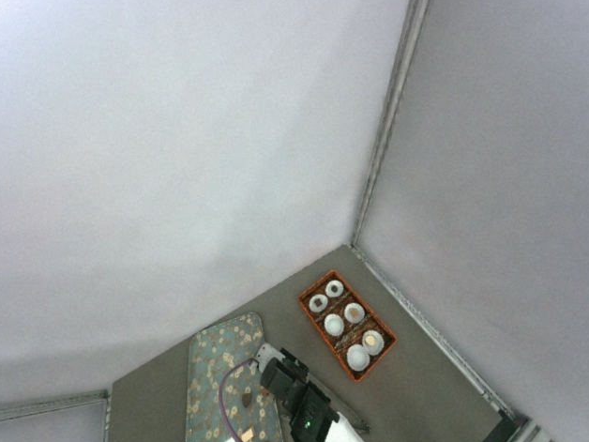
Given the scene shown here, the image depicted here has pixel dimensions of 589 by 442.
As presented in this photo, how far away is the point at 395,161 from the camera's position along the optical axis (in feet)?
1.720

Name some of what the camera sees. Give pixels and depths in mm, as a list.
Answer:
- divided container (348, 334): 653 mm

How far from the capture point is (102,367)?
0.584m

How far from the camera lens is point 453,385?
0.578 m

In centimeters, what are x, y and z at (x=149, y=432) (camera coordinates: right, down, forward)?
(-47.8, 69.5, 59.3)

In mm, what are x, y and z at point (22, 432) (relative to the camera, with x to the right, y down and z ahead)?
(-743, 575, 490)

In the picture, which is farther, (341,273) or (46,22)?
(341,273)

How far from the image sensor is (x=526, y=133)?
288 mm

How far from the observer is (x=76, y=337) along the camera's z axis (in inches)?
17.47

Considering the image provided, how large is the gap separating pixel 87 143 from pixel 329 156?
0.438 metres

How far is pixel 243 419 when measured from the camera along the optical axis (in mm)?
581

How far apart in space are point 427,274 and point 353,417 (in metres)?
0.511

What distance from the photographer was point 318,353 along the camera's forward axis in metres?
0.667

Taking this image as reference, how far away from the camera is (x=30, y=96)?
0.625ft

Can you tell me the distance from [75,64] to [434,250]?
792 millimetres

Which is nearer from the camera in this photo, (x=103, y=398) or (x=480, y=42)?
(x=480, y=42)

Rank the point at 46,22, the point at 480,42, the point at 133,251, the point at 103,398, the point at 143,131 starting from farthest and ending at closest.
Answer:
the point at 103,398 → the point at 133,251 → the point at 480,42 → the point at 143,131 → the point at 46,22

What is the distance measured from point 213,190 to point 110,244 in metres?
0.209
